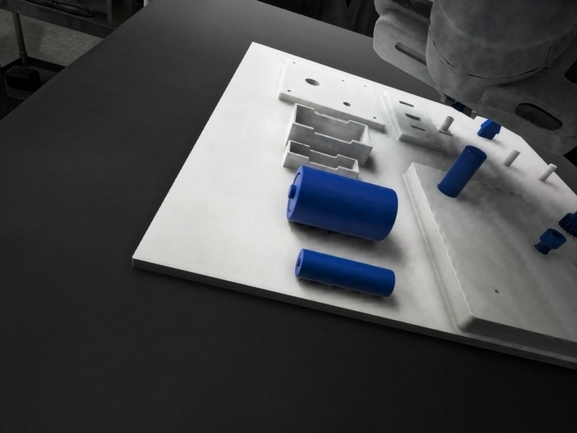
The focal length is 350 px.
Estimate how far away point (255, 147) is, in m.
0.26
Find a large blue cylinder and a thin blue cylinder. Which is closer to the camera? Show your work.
Large blue cylinder: pixel (338, 206), depth ≈ 19.3 cm
Thin blue cylinder: pixel (313, 269), depth ≈ 17.2 cm
Comparison: 17.2 < 19.3
Closer to the camera: thin blue cylinder
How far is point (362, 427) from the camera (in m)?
0.14
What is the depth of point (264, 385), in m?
0.14
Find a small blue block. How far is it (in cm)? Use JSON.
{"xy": [493, 127], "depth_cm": 42.2}
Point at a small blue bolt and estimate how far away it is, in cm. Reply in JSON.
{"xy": [549, 243], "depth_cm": 23.4}
